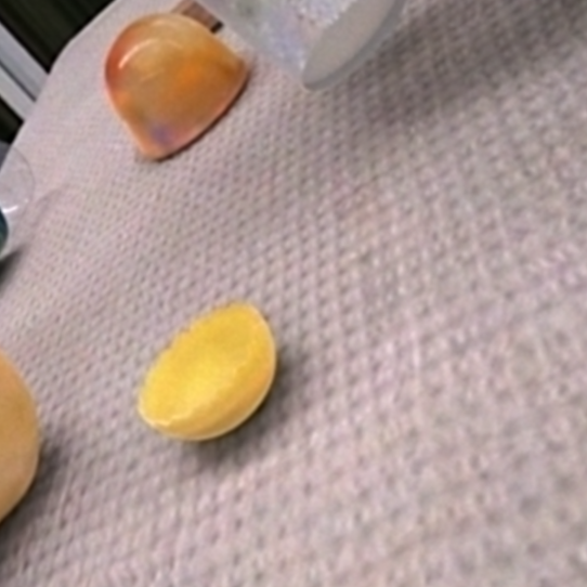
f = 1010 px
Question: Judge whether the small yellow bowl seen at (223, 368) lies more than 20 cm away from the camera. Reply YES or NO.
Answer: YES

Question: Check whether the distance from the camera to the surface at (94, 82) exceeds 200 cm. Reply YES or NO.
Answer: NO

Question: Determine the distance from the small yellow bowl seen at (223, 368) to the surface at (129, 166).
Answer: around 29.0 cm

